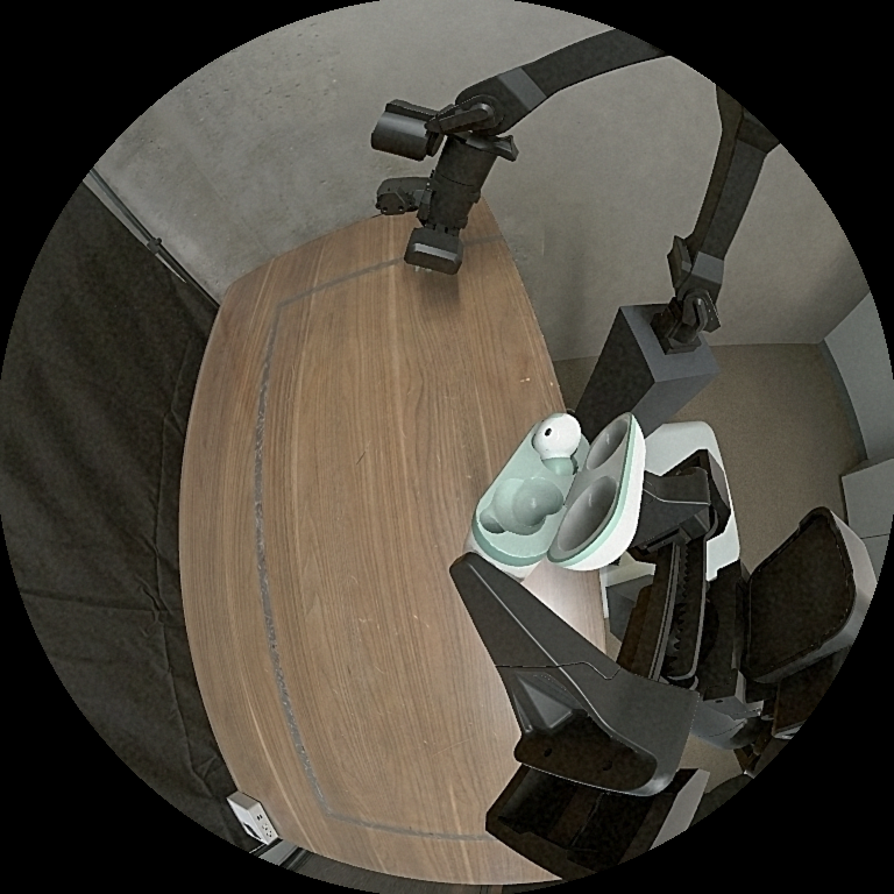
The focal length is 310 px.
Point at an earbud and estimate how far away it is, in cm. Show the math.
Location: (565, 428)
Opposite edges: (550, 470), (562, 413)
Apparent size = √((562 - 550)² + (470 - 413)²) = 58 px
Real size ≈ 1.7 cm
Depth = focal length · real size / apparent size = 310 · 1.7 / 58 = 9.1 cm
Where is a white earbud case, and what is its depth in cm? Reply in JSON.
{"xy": [540, 504], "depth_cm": 8.8}
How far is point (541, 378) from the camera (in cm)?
39.5
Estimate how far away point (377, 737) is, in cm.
29.3
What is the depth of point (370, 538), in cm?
37.9
